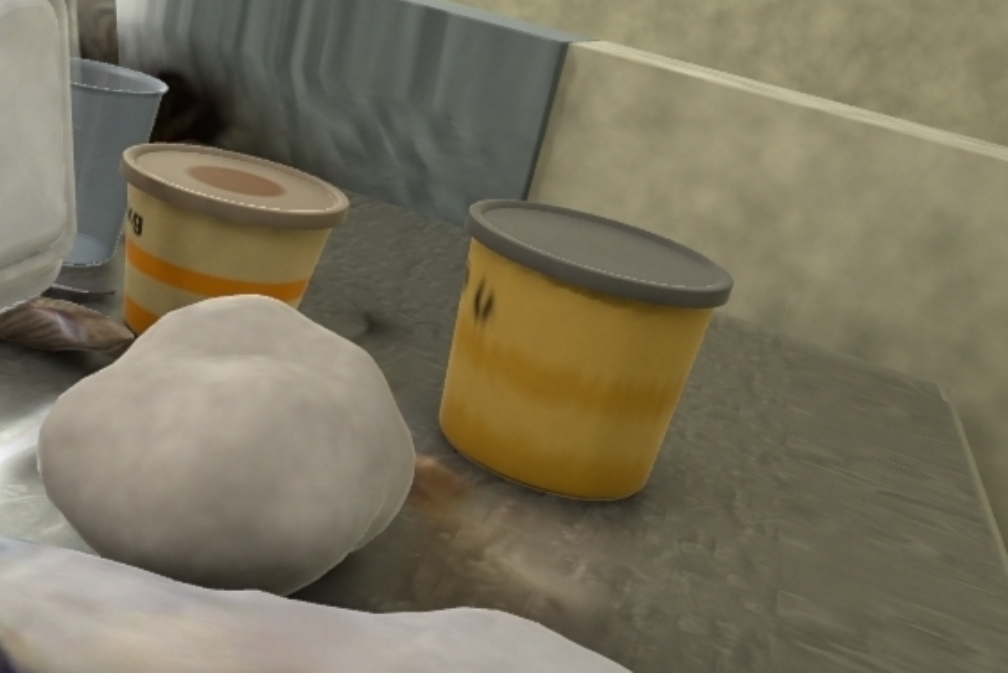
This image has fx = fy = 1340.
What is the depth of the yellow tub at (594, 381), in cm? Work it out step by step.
Actual size ≈ 12.8 cm
Edges: (456, 321), (683, 386)
Size in pixels = sqrt((683 - 456)^2 + (386 - 321)^2) = 236 px
Distance from the camera = focal length * actual size / size in pixels = 1340 * 12.8 / 236 = 72.7 cm
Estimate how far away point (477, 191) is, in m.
1.297
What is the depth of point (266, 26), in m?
1.363
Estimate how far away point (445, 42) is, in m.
1.292
